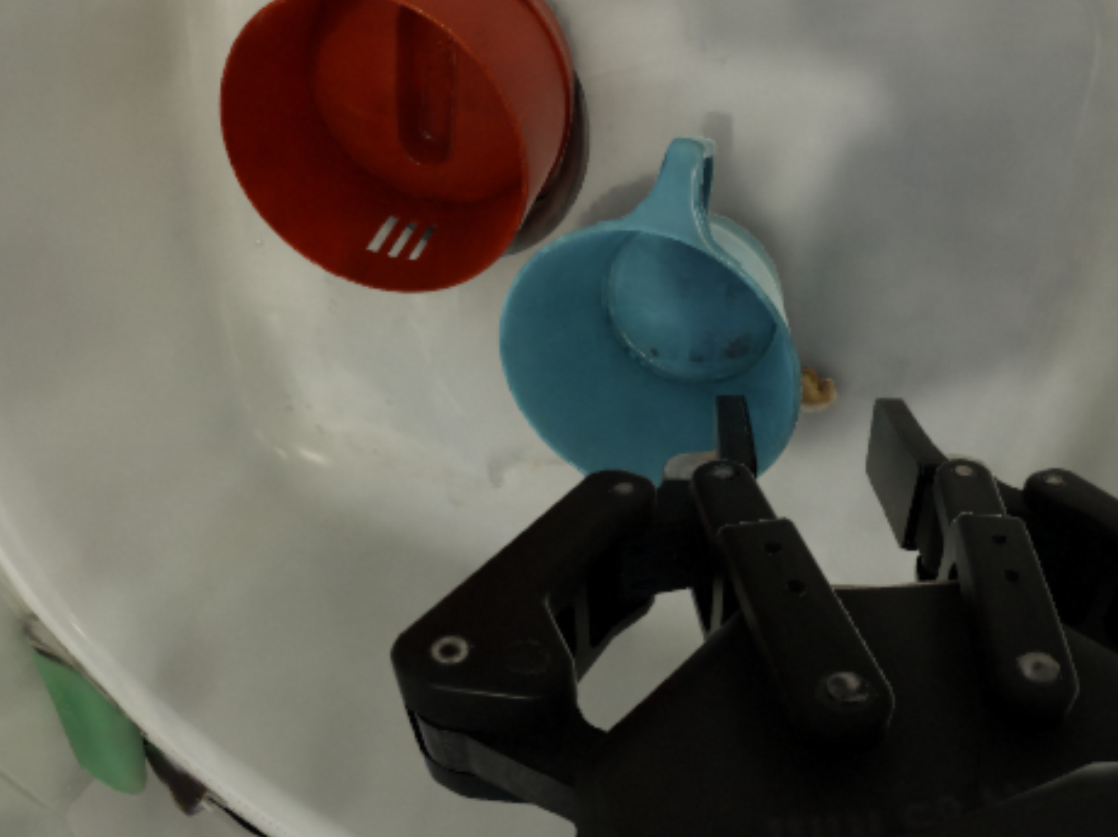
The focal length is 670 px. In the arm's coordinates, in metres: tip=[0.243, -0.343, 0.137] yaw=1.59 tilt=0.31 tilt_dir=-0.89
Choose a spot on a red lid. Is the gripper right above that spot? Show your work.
Red lid: at (321, 93)
Where the gripper would land: (831, 291)
Error right in the picture ~ -0.209 m
Error up in the picture ~ 0.074 m
Picture right, in the arm's axes = (cos(yaw), sin(yaw)) = (cos(1.59), sin(1.59)) = (-0.019, 1.000)
Picture up, in the arm's axes = (-sin(yaw), cos(yaw)) = (-1.000, -0.019)
Move = error right * picture right + error up * picture up = -0.209 * (-0.019, 1.000) + 0.074 * (-1.000, -0.019) = (-0.070, -0.210) m
New position = tip + move = (0.243, -0.343) + (-0.070, -0.210) = (0.173, -0.553) m
Length of the move = sqrt((-0.070)**2 + (-0.210)**2) = 0.221 m
Lined up (within 0.02 m)? 0.221 >= 0.02, so no
